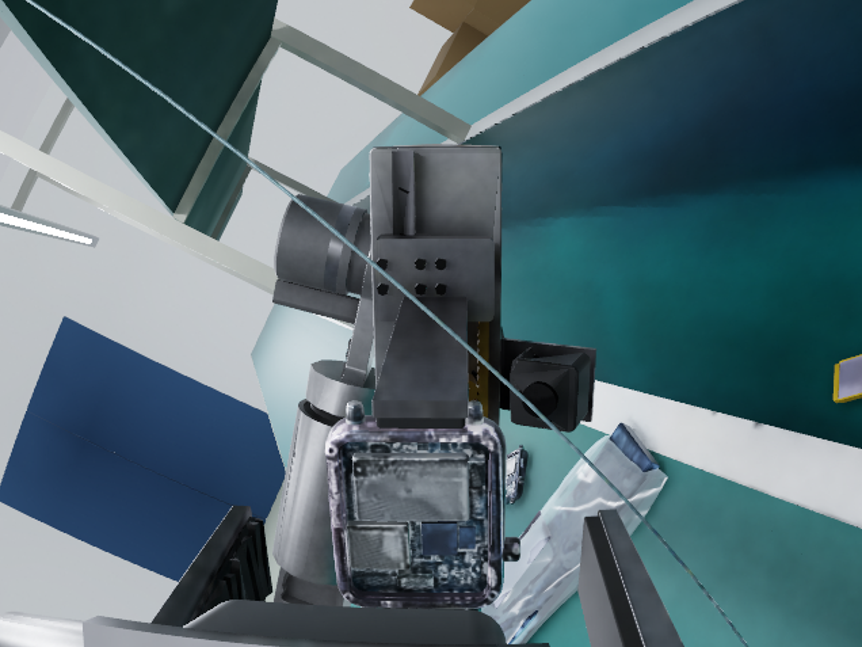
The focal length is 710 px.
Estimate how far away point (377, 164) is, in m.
0.23
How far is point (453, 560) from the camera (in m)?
0.16
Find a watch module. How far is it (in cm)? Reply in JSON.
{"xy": [405, 545], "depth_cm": 15.6}
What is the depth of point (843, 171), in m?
0.41
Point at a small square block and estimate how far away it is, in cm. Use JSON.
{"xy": [847, 376], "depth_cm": 33.7}
